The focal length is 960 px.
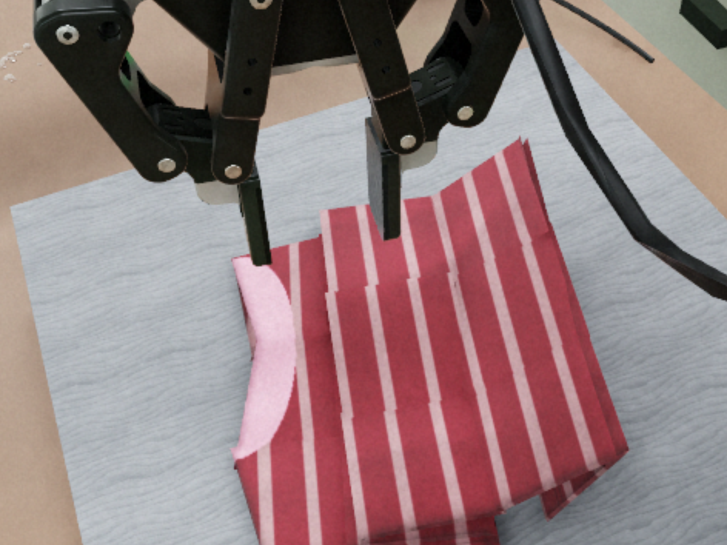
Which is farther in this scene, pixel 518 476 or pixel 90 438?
pixel 90 438

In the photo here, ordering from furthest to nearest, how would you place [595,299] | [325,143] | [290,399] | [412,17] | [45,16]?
[412,17]
[325,143]
[595,299]
[290,399]
[45,16]

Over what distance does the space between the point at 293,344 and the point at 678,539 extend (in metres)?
0.250

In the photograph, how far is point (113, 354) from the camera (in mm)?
623

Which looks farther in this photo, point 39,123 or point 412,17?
point 412,17

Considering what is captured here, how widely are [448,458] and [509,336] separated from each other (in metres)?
0.079

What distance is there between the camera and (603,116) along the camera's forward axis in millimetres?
741

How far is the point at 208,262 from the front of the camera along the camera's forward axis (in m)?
0.671

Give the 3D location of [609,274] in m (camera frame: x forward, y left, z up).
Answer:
(0.634, -0.164, -0.002)

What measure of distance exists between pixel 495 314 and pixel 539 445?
0.091 metres

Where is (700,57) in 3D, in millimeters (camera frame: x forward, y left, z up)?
(2051, -732, 467)

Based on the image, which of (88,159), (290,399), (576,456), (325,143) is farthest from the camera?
(88,159)

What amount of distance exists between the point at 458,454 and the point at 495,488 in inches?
1.17

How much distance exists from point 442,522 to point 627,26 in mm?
615

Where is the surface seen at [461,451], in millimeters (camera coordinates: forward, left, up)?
(532, -55, -100)

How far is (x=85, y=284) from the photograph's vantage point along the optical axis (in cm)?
66.7

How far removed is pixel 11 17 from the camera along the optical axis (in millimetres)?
1033

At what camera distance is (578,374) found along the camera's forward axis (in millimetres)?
514

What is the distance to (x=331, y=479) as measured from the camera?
21.24 inches

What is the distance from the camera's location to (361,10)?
0.811 ft

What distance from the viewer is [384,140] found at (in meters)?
0.293

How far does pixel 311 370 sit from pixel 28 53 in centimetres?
58.2

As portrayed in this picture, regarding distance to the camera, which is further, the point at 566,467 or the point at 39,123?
the point at 39,123
